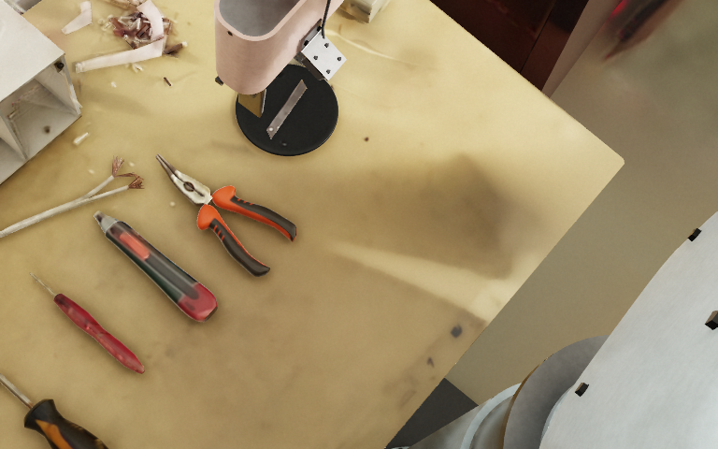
<question>Estimate how far from the lens the point at (x=109, y=195) is. Round it.</question>
<answer>about 0.84 m</answer>
<question>What's the range from the camera to the white wire seen at (x=14, y=228)? Round it.</question>
<answer>about 0.82 m</answer>
<question>What is the depth value of the pale pink strips seen at (x=123, y=56)? Round it.</question>
<answer>about 0.89 m</answer>
